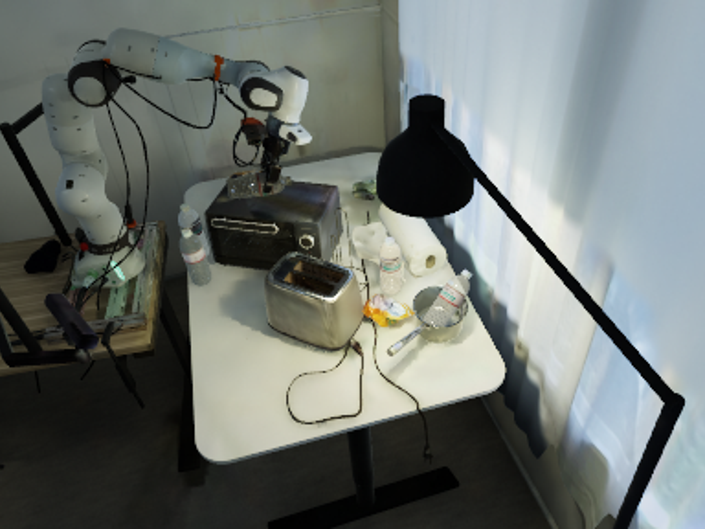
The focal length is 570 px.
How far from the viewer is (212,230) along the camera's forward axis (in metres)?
1.744

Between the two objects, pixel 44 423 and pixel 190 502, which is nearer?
pixel 190 502

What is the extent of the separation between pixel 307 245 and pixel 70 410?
1.406 metres

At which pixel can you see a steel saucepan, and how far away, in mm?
(436, 333), 1506 mm

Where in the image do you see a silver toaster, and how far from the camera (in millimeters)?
(307,302), 1460 millimeters

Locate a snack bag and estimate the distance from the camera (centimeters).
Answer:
(384, 313), 157.5 centimeters

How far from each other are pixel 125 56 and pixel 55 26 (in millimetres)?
935

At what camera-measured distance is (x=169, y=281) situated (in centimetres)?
291.1

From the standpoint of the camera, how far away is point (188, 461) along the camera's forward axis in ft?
6.997

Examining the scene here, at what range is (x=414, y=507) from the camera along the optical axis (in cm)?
196.6

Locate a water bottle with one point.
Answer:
(452, 289)

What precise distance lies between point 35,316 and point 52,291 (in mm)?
112

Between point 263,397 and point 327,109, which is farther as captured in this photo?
point 327,109

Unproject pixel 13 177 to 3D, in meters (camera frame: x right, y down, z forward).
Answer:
(-1.369, -0.354, 2.382)

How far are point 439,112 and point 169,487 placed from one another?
1748 mm

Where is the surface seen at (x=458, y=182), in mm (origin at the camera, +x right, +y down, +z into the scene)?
(190, -146, 1012)

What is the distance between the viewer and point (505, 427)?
210.9 centimetres

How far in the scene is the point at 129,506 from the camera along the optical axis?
2057mm

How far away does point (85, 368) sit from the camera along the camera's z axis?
8.326ft

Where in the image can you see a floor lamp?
[410,186]

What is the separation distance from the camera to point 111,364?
2542 mm

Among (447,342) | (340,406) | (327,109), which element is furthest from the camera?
(327,109)
